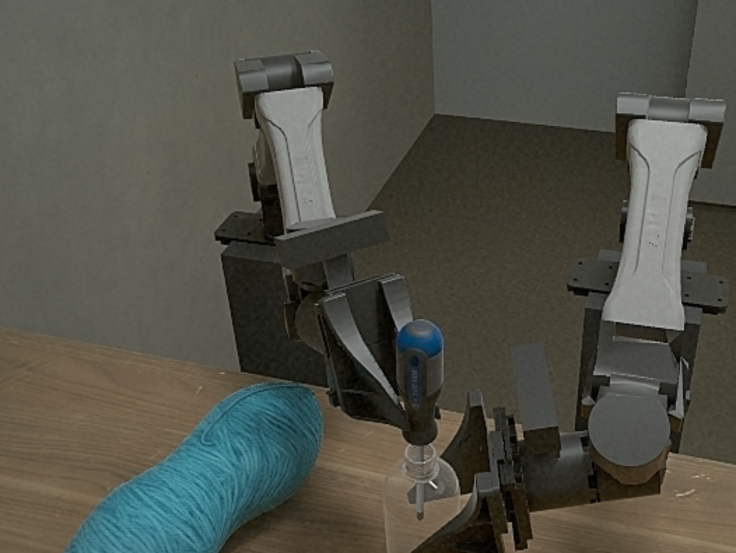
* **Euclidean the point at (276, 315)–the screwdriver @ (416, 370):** 0.7 m
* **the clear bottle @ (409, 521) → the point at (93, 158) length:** 1.2 m
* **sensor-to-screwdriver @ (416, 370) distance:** 0.7 m
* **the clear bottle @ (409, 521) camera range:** 0.7 m
